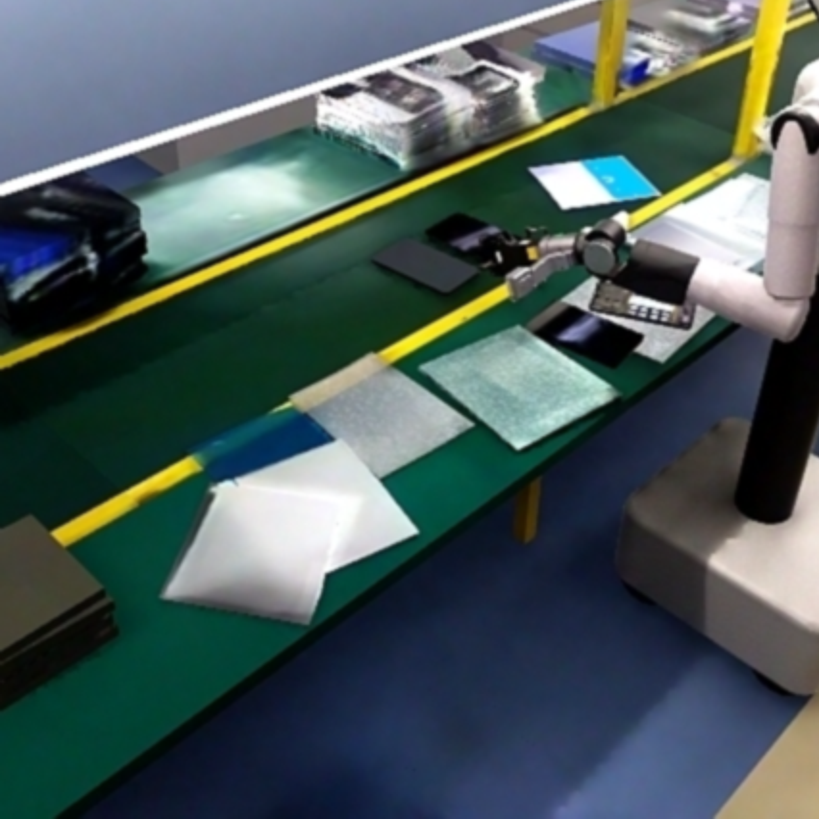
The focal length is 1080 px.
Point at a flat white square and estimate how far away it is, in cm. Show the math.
Position in the image: (245, 550)
Opposite edges: (186, 538), (326, 564)
Span in the image = √((326 − 186)² + (564 − 538)²) = 142 px
Actual span ≈ 20.3 cm
Distance from the camera = focal length × actual span ÷ span in the image = 1080 × 20.3 ÷ 142 = 154.4 cm
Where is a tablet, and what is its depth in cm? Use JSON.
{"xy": [450, 273], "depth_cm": 211.1}
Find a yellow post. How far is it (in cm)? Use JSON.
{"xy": [756, 75], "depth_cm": 249.8}
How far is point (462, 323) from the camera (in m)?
1.990
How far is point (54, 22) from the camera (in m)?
1.213
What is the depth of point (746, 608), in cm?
218.9
